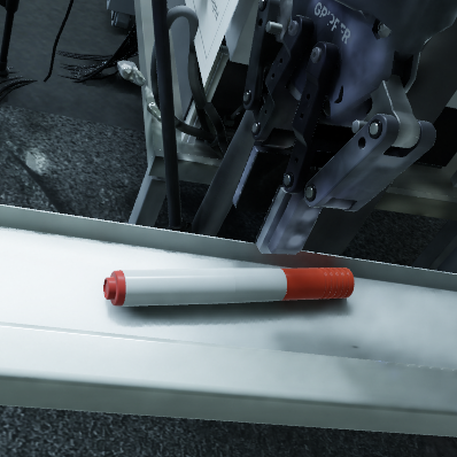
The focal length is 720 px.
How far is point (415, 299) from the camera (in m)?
0.42
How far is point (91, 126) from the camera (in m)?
1.43
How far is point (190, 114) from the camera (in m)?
1.03
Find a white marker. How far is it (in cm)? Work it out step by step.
Location: (196, 287)
Edge pixels: (103, 288), (286, 283)
Size in the image = √((286 − 103)² + (288 − 283)²) = 183 px
Actual size ≈ 9.5 cm
Distance = focal length × actual size / size in the image = 720 × 9.5 / 183 = 37.4 cm
